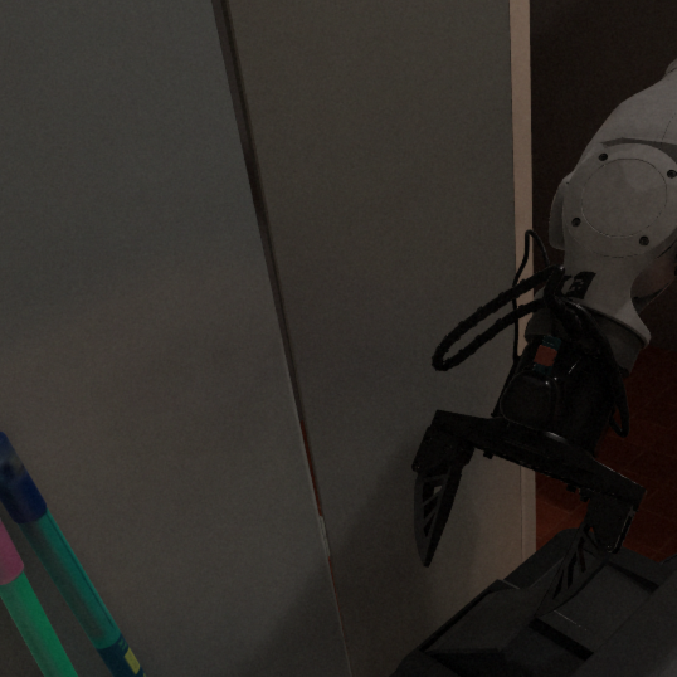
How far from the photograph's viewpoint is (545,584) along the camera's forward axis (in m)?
0.608

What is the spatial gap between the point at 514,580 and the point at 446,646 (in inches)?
3.77

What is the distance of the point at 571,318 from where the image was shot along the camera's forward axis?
488 millimetres

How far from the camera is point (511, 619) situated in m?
0.526

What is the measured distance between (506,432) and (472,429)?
0.036 meters

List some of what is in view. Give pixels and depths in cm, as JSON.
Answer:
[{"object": "teal broom handle", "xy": [74, 585], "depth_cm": 65.3}]

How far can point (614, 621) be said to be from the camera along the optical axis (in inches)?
22.52

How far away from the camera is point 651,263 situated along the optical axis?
526 millimetres

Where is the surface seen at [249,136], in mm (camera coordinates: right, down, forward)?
(-75, -173, 774)

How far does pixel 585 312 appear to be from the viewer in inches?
20.17

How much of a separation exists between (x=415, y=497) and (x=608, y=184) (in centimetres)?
23.6

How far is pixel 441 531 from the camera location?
561 millimetres

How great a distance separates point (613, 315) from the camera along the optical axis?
1.691 feet

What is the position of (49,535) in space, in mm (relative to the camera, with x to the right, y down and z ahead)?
(-215, 149, 632)
